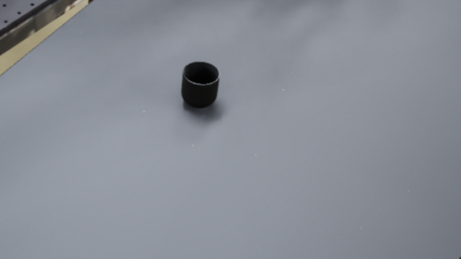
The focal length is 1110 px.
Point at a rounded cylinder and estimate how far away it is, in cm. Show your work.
Position in the image: (195, 81)
Endpoints: (198, 108), (202, 61)
Span in the image = √((202 - 198)² + (108 - 61)²) = 47 px
Actual span ≈ 6.8 cm
Depth = focal length × actual span / span in the image = 1110 × 6.8 / 47 = 160.6 cm
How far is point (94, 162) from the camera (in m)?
1.480
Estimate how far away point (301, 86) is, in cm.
163.3
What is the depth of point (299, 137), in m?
1.549
